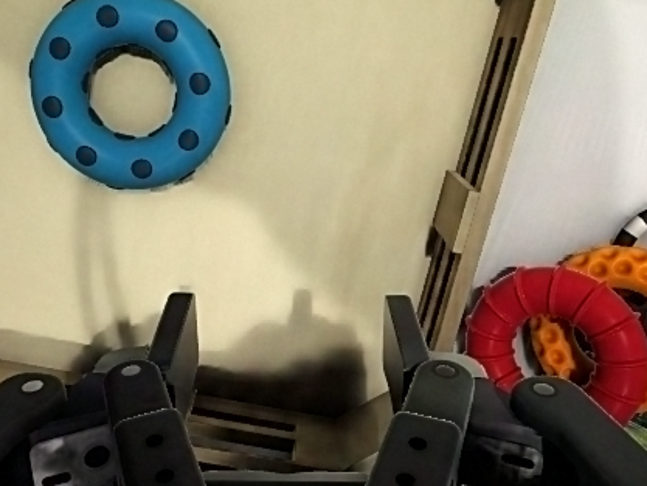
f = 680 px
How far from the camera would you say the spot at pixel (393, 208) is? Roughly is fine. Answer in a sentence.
The spot at pixel (393, 208) appears at a camera distance of 37 cm.
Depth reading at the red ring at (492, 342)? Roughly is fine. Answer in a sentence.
The red ring at (492, 342) has a depth from the camera of 37 cm.
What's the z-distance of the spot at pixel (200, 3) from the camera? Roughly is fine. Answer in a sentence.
Along the camera's viewing axis, the spot at pixel (200, 3) is 33 cm out.
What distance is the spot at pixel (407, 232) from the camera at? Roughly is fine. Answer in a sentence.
The camera sees the spot at pixel (407, 232) at a depth of 37 cm.
